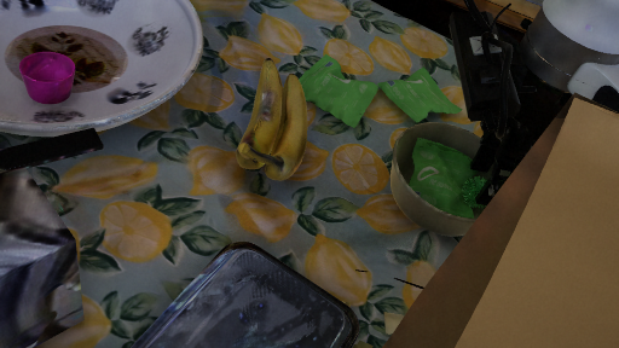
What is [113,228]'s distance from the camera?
59.9 centimetres

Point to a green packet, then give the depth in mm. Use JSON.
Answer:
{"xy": [350, 97], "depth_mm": 794}

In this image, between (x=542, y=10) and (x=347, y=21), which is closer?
(x=542, y=10)

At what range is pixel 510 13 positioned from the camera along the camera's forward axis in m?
0.959

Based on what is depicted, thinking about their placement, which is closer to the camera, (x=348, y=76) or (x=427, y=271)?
(x=427, y=271)

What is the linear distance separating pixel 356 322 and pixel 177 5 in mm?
467

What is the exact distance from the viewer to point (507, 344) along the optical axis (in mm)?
278

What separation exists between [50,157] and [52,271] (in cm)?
9.2

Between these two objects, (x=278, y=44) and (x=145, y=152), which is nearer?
(x=145, y=152)

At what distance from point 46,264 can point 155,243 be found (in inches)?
6.64

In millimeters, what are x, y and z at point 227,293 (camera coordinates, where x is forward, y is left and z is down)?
(519, 71, 103)

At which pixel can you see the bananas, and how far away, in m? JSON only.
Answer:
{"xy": [287, 137], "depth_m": 0.694}

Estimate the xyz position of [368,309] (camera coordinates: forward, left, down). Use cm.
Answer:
(60.3, -5.9, 13.7)

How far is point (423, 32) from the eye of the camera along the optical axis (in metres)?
0.963

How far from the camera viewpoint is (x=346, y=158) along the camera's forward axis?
0.739 meters

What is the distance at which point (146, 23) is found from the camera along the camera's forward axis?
30.55 inches

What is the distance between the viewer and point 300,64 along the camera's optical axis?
838 millimetres

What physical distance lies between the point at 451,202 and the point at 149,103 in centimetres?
35.8

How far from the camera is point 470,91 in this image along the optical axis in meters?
0.512

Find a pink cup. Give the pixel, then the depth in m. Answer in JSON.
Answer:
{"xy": [59, 69], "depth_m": 0.685}

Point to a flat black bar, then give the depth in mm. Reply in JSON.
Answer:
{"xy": [84, 145], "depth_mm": 492}
